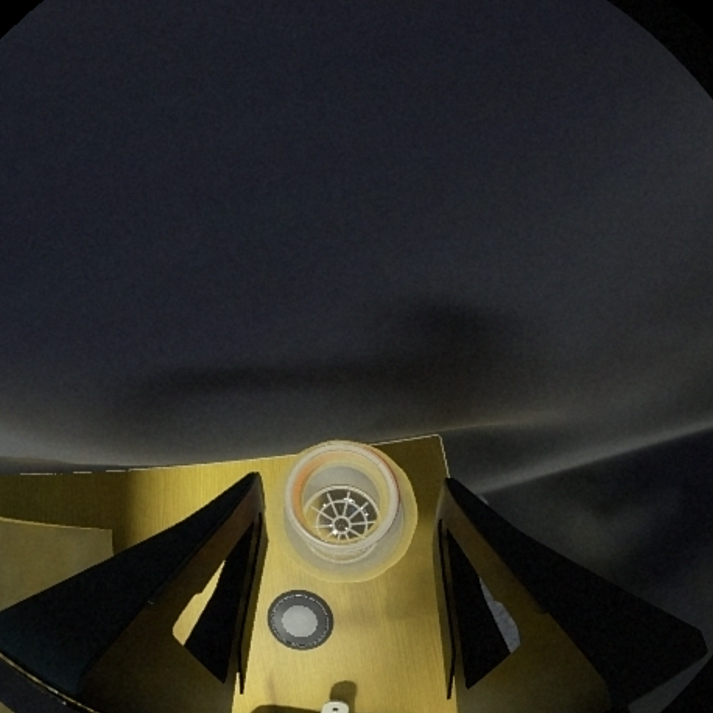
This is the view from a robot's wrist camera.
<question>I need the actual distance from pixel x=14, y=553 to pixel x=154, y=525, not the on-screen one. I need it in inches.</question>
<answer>6.0 inches</answer>
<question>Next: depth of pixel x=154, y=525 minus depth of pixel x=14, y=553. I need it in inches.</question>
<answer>5.7 inches</answer>
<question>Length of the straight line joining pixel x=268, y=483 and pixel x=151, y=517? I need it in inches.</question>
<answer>4.9 inches</answer>
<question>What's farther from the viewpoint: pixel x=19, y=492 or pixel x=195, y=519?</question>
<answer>Pixel x=19, y=492</answer>
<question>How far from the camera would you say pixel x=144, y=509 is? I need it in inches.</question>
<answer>10.4 inches</answer>
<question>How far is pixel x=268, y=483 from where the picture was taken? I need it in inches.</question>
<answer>11.2 inches</answer>
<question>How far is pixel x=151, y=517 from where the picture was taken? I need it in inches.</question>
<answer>10.3 inches</answer>
